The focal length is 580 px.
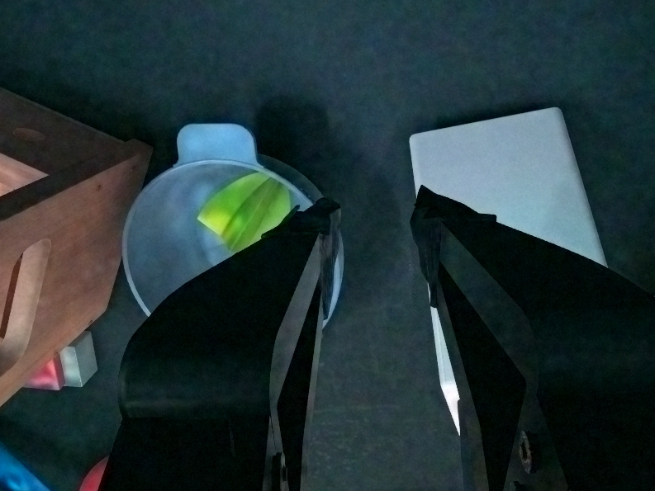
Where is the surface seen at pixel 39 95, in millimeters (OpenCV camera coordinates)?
(-171, -90, 349)

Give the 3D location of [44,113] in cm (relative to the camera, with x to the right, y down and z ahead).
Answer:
(-16.1, -7.6, 33.5)

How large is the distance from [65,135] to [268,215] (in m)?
0.119

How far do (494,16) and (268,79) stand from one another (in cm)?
12.6

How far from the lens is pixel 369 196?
338mm

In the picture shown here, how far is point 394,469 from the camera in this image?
41.5 cm

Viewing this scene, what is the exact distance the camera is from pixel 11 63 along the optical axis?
344 mm

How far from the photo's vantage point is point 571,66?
29.0 cm

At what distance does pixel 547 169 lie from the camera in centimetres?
25.8

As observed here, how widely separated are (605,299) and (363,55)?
0.838 feet

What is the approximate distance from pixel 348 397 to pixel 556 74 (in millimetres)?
242

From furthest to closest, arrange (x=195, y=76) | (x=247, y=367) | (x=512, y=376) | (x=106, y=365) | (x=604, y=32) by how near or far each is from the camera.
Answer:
(x=106, y=365) → (x=195, y=76) → (x=604, y=32) → (x=512, y=376) → (x=247, y=367)

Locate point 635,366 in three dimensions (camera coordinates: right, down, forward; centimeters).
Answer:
(3.9, 1.5, 7.2)

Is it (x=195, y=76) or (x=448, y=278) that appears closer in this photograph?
(x=448, y=278)

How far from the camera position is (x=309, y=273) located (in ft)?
0.350

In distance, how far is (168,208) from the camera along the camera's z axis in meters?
0.341

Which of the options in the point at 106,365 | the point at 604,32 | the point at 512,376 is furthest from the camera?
the point at 106,365

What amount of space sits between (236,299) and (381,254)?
26.7cm

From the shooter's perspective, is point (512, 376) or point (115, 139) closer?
point (512, 376)

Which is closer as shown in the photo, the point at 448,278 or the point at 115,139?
the point at 448,278

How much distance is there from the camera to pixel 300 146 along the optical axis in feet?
1.093

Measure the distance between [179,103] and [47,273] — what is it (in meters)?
0.117

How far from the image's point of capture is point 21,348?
0.308 m
